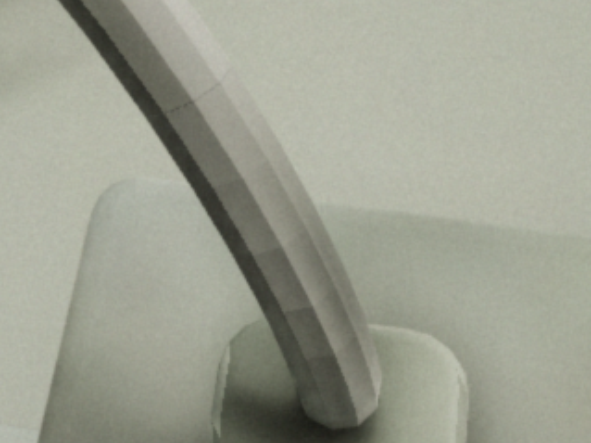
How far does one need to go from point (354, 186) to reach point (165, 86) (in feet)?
0.447

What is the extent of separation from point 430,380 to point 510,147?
0.120m

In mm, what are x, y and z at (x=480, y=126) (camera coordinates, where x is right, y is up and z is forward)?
(23, 12, 198)

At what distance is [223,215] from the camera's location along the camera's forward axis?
61 millimetres

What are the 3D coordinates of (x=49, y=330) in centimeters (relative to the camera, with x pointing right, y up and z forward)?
(-2.8, -1.2, 18.3)

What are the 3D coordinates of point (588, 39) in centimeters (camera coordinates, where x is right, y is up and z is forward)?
(3.8, 2.3, 20.5)

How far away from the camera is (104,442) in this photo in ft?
0.309

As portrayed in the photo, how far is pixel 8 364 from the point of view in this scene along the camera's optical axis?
0.181 metres

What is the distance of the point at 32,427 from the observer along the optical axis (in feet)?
0.581

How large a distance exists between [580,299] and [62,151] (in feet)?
0.356

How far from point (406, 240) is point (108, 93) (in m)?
0.106

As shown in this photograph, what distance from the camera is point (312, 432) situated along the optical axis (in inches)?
3.06

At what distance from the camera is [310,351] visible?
6.6cm

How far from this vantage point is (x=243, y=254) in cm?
6.2

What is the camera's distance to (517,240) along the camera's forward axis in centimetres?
10.1

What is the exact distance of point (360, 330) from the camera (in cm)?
6.7
